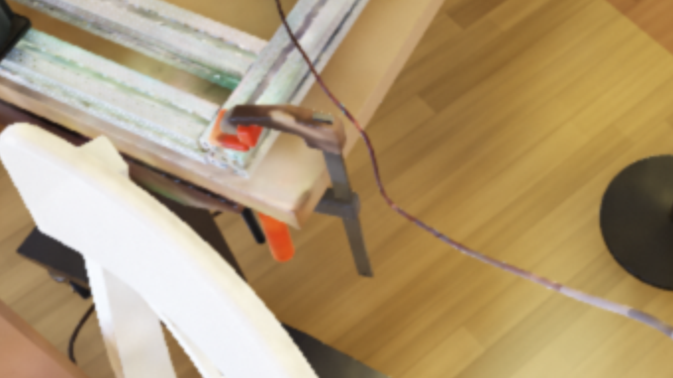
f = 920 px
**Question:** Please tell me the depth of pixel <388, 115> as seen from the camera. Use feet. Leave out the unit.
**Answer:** 5.5

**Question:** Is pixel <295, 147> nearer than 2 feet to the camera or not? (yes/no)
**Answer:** no

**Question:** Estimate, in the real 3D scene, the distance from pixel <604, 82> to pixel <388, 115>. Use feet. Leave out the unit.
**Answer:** 1.3

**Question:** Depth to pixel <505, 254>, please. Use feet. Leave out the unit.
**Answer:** 5.0

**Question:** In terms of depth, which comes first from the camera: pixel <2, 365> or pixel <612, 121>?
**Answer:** pixel <2, 365>

